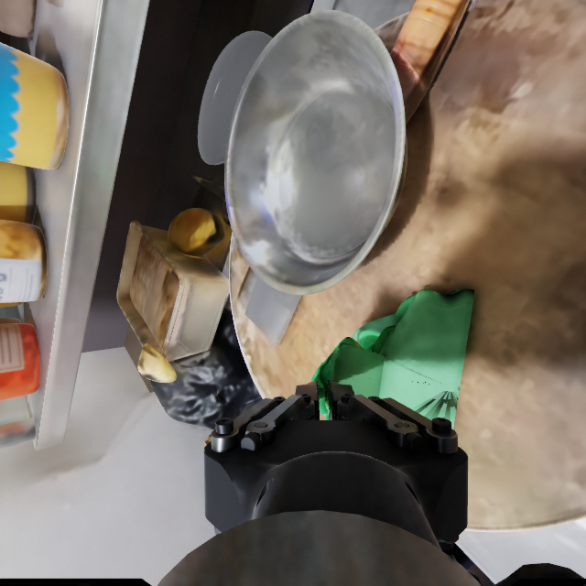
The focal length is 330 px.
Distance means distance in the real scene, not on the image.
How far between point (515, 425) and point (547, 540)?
154mm

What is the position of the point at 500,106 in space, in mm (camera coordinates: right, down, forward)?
(143, -129, 225)

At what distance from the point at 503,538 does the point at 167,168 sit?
75.4 centimetres

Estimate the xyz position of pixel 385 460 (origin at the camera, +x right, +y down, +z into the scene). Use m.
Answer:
(0.031, 0.056, 0.109)

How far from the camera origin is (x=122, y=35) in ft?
0.751

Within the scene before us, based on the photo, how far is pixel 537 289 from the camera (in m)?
0.214

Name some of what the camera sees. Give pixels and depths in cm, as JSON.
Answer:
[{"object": "metal bowl", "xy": [304, 164], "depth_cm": 30.8}, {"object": "shiny golden-brown ball", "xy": [190, 236], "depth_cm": 50.2}]

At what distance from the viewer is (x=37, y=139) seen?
0.841 feet

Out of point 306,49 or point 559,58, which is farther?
point 306,49

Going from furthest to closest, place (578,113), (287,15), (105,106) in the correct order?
1. (287,15)
2. (105,106)
3. (578,113)

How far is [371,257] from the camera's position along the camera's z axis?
0.971 ft

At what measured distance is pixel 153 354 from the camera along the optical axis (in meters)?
0.462

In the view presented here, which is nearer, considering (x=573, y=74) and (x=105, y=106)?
(x=573, y=74)

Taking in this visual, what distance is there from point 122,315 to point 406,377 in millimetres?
743

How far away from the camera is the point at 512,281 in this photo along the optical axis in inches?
8.80

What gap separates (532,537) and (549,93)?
358mm

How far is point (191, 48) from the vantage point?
58.8 centimetres

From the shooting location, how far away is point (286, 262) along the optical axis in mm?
311
